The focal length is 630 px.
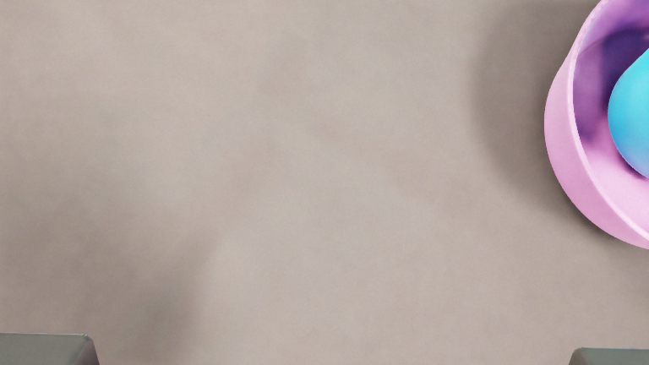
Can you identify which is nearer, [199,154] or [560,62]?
[199,154]

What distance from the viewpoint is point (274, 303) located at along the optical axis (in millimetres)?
252

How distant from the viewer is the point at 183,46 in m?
0.267

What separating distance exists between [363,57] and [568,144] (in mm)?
92

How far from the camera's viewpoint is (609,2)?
0.783 feet

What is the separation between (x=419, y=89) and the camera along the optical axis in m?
0.273

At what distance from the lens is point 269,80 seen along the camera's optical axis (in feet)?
0.879

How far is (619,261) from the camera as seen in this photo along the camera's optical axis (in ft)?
0.876

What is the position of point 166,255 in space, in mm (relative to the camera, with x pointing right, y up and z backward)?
(-63, -29, -252)

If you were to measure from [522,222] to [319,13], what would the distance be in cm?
12.5

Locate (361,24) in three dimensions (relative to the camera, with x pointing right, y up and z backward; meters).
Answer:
(0.016, 0.069, -0.276)

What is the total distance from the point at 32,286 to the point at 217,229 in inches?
2.92

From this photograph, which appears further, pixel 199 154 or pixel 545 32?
pixel 545 32

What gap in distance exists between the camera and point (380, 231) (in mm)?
261

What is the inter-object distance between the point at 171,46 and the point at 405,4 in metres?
0.103

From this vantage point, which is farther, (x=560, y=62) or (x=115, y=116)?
(x=560, y=62)

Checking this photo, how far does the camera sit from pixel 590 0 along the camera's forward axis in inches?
11.30

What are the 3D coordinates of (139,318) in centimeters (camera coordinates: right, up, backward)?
(-7.2, -5.3, -24.7)

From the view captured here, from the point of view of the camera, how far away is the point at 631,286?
266 mm

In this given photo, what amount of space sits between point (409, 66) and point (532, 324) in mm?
120

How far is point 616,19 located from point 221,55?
166 millimetres
